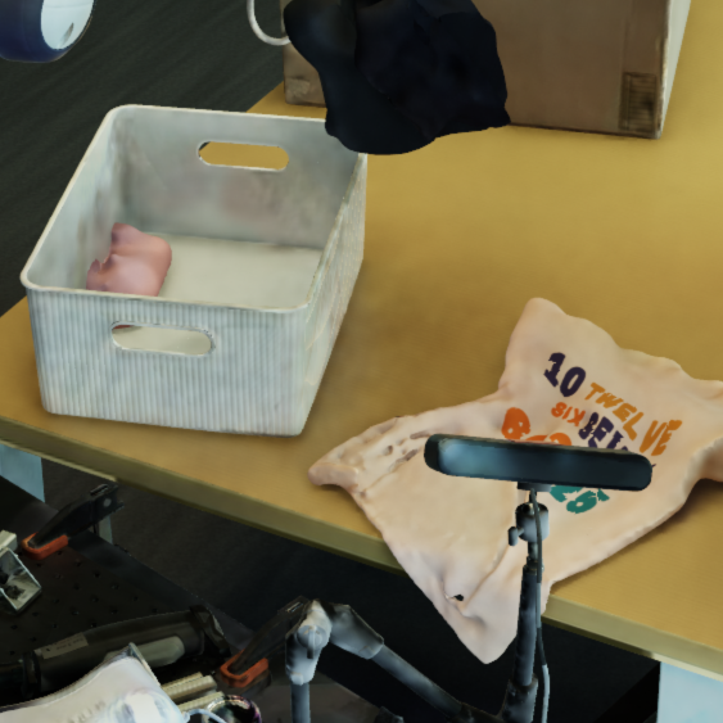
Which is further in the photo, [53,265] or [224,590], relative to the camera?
[224,590]

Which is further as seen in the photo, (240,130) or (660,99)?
(660,99)

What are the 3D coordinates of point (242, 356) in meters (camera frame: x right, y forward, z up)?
(-0.117, 2.645, 0.005)

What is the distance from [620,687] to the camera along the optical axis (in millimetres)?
3504

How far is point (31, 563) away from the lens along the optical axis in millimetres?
2518

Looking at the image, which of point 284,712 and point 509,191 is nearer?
point 284,712

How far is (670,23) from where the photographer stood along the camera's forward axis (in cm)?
313.3

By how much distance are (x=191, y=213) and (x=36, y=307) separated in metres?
0.386

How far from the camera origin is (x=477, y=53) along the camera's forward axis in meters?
2.664

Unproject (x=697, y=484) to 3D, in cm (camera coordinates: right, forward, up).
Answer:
(32.8, 263.5, -12.0)

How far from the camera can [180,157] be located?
9.744 feet

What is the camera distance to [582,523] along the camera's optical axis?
2570 millimetres

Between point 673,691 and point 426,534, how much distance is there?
0.274 m

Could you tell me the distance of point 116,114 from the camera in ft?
9.655

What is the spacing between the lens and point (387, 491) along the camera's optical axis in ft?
8.581

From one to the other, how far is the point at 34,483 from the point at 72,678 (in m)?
0.547

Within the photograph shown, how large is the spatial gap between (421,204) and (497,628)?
2.359ft
